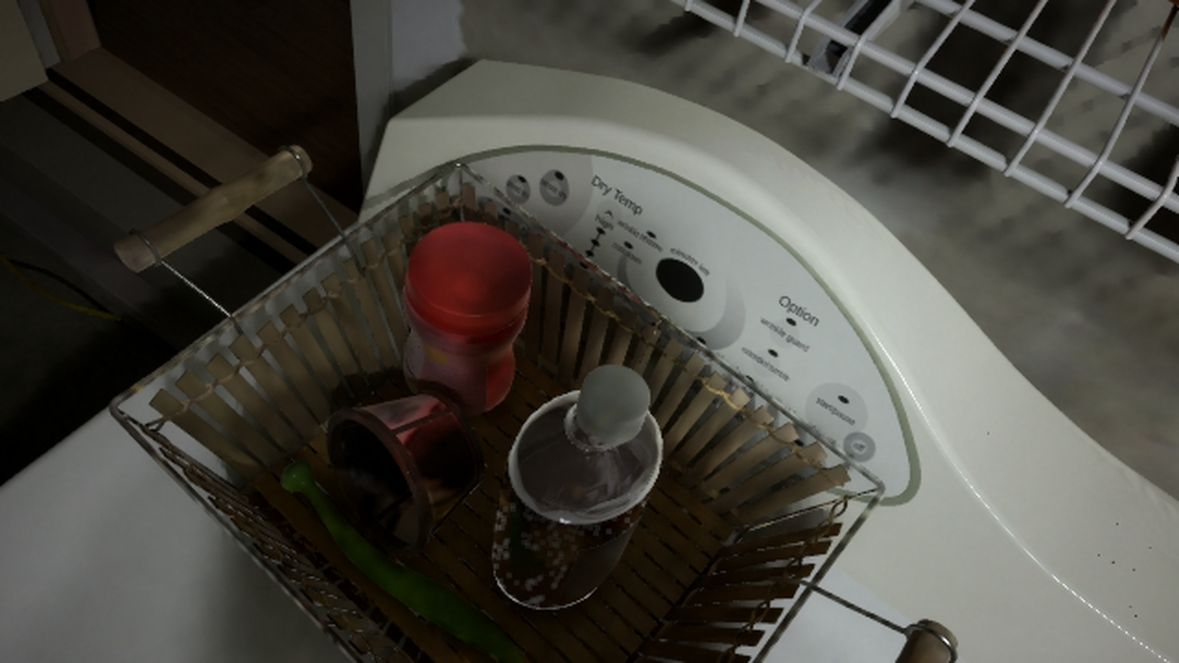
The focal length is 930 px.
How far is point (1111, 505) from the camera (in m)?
0.537
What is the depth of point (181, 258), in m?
1.533
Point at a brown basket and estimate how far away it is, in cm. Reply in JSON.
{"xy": [934, 643], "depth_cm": 39.8}
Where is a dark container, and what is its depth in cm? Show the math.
Position in the image: (385, 490)
Endpoints: (379, 403), (440, 525)
Size in the image = sqrt((440 - 379)**2 + (525 - 403)**2) = 136 px
Actual size ~ 7.3 cm
Distance = focal length * actual size / size in the image = 930 * 7.3 / 136 = 49.9 cm
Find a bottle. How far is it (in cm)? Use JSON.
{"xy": [564, 494], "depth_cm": 40.3}
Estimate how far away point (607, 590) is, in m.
0.535
